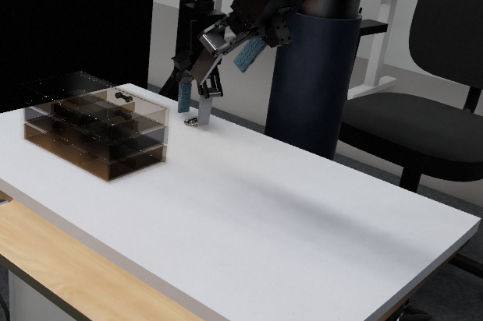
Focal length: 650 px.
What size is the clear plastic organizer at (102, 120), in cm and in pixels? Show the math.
Actual size ≈ 27.1 cm
Opposite edges: (19, 98), (168, 156)
Size in pixels = √((168 - 19)² + (156 - 98)²) = 160 px
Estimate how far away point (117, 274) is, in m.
0.829
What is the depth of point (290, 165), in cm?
113.9
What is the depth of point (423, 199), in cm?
105.8
